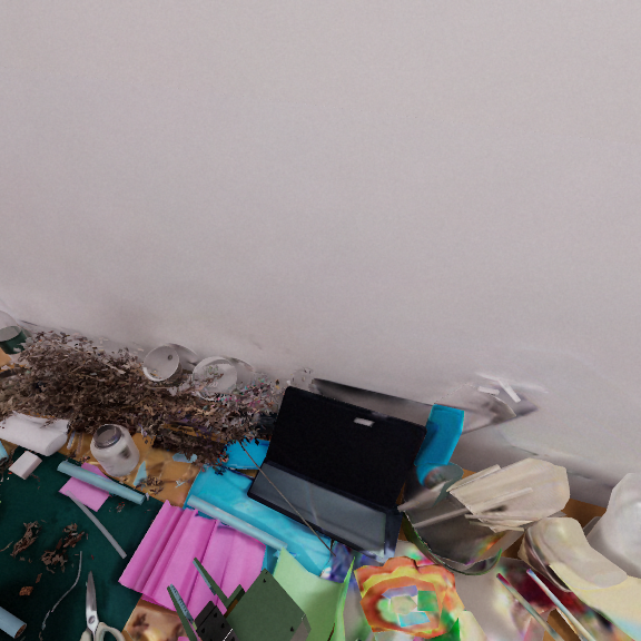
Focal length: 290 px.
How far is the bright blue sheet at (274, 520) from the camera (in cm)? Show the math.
Real size ≈ 30.6 cm
Opposite edges: (193, 480), (325, 546)
Apparent size = √((325 − 193)² + (546 − 480)²) = 148 px
Depth = focal length × real size / apparent size = 290 × 30.6 / 148 = 60.0 cm
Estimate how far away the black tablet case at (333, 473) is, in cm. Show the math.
Real size ≈ 29.1 cm
Opposite edges: (266, 453), (399, 493)
Apparent size = √((399 − 266)² + (493 − 453)²) = 139 px
Depth = focal length × real size / apparent size = 290 × 29.1 / 139 = 60.7 cm
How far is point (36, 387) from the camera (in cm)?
77.4
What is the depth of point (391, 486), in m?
0.596
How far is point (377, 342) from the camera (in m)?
0.567
